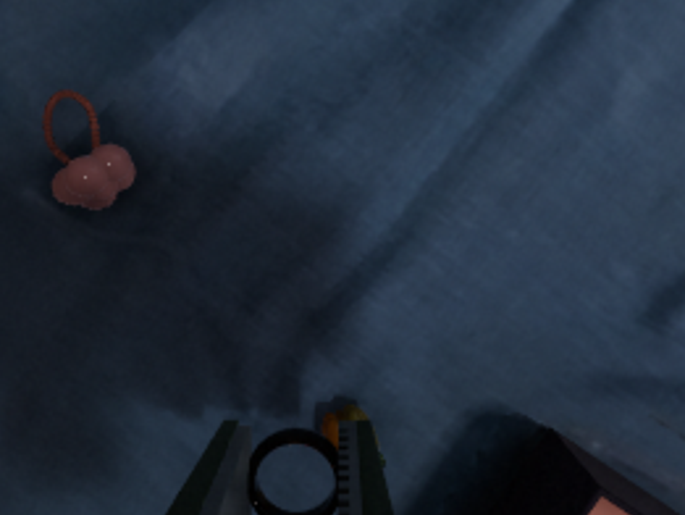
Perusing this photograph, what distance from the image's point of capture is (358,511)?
0.099m

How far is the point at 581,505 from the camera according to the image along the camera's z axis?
14.8 centimetres

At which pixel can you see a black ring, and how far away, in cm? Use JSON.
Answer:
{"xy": [269, 445], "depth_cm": 12.9}

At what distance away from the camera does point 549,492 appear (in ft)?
0.526

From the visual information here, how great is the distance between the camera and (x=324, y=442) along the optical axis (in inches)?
5.11

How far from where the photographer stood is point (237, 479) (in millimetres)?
117

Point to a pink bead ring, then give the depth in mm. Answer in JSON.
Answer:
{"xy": [82, 177], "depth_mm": 139}

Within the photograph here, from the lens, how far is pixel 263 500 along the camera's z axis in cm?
13.4

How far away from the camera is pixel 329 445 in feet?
0.427
